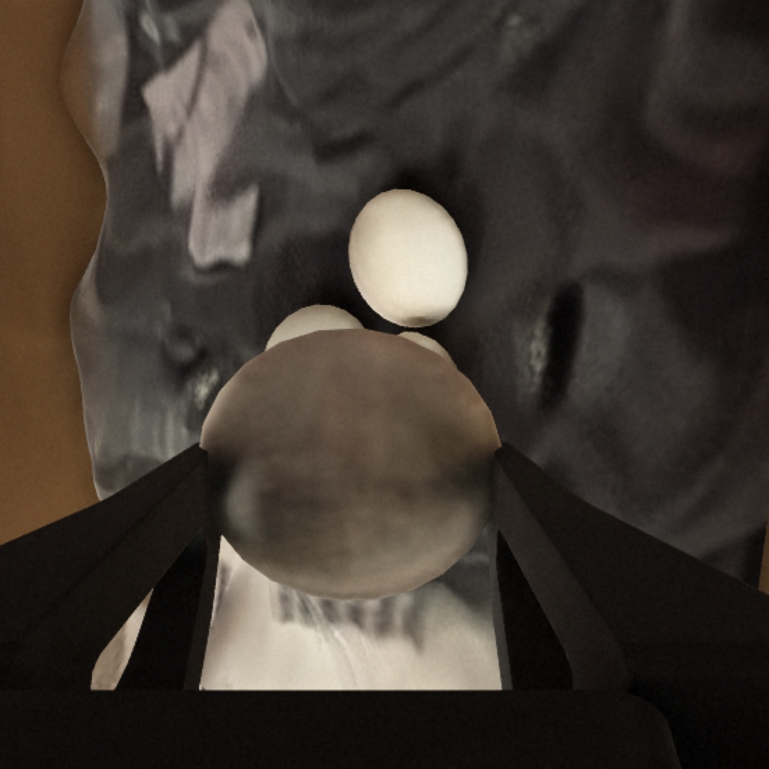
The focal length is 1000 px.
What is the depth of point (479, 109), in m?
0.319
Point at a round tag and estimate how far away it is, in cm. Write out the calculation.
Location: (297, 454)
Edge pixels: (200, 442), (493, 485)
Size in the image = sqrt((493 - 200)**2 + (485 - 442)**2) = 296 px
Actual size ~ 4.3 cm
Distance = focal length * actual size / size in the image = 1000 * 4.3 / 296 = 14.5 cm
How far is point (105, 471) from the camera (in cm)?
46.9
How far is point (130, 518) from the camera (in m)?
0.113
